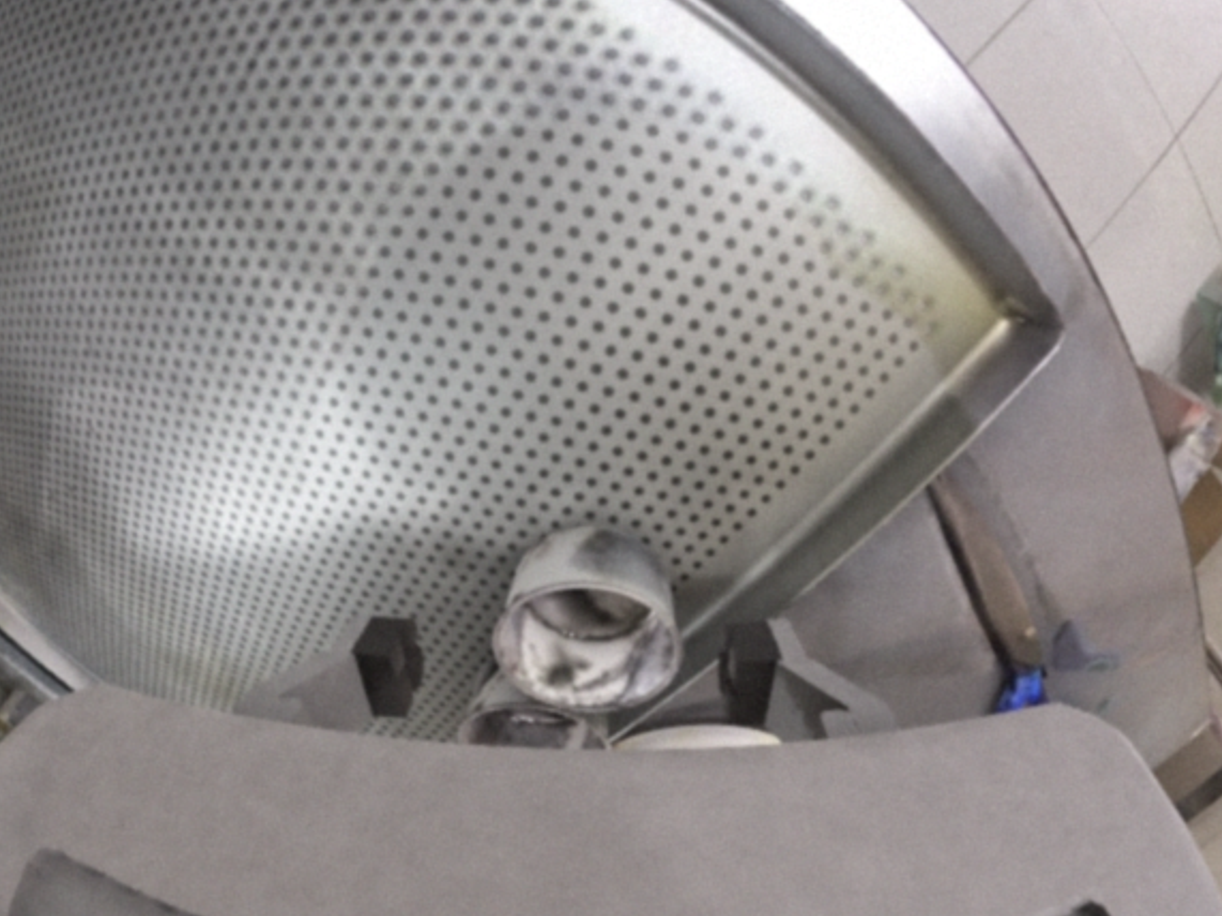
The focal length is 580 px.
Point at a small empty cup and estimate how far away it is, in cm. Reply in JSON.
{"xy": [598, 626], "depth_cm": 15.4}
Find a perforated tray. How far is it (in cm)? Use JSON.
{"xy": [39, 681], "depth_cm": 19.7}
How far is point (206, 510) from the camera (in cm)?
13.9
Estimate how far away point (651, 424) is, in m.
0.123
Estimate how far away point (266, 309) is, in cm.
10.9
